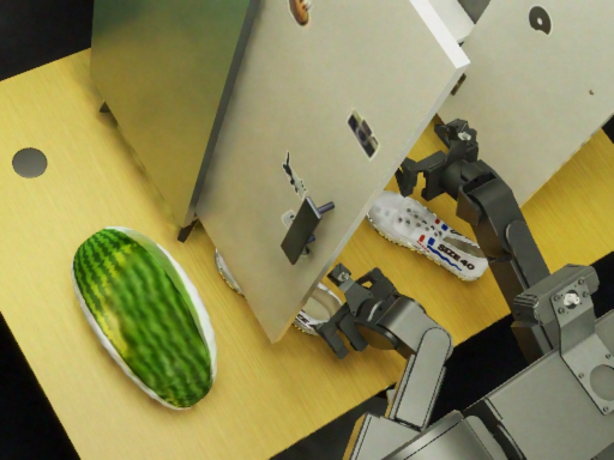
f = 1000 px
I wonder if the surface at (x=265, y=64) is further away from the camera than the white canvas sneaker near (x=411, y=230).
(1) Yes (2) No
=> (2)
Okay, the surface at (x=554, y=205) versus the surface at (x=578, y=368): which one's closer to the camera?
(1) the surface at (x=554, y=205) (2) the surface at (x=578, y=368)
=> (2)
how far away is the surface at (x=178, y=134) from the camera in this shot
(1) 22 centimeters (2) 77 centimeters (3) 145 centimeters (4) 41 centimeters
=> (3)
What's the depth to the surface at (x=307, y=133)?
(1) 71 centimeters (2) 115 centimeters
=> (2)
How far does the surface at (x=25, y=146) lie from the point of view of this shot?
(1) 321 centimeters (2) 174 centimeters
=> (2)
What distance is there between the white canvas sneaker near (x=411, y=230) and the surface at (x=434, y=219)?
(1) 8 centimeters (2) 14 centimeters (3) 23 centimeters (4) 5 centimeters
=> (4)
How far is the surface at (x=434, y=219) from where the picture was taken?
(1) 182 centimeters (2) 354 centimeters (3) 93 centimeters
=> (1)
